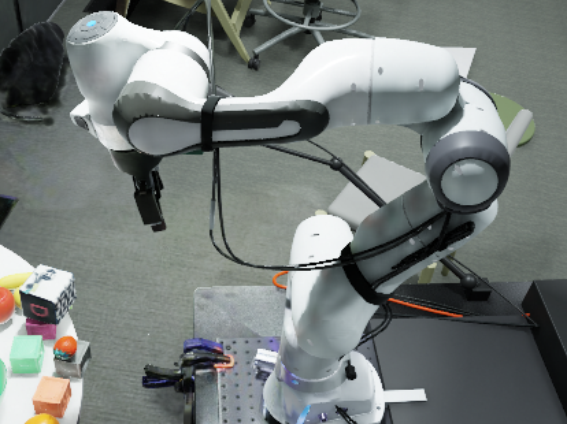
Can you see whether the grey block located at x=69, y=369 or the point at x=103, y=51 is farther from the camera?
The grey block located at x=69, y=369
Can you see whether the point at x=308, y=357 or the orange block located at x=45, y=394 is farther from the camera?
The orange block located at x=45, y=394
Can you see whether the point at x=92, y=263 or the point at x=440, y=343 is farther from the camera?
The point at x=92, y=263
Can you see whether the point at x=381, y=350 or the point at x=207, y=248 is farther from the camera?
The point at x=207, y=248
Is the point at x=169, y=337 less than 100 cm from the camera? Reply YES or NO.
NO
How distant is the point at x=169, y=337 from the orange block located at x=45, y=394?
Approx. 108 cm
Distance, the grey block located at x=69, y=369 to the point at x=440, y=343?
Approx. 76 cm
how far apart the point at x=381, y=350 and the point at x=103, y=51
Approx. 88 cm
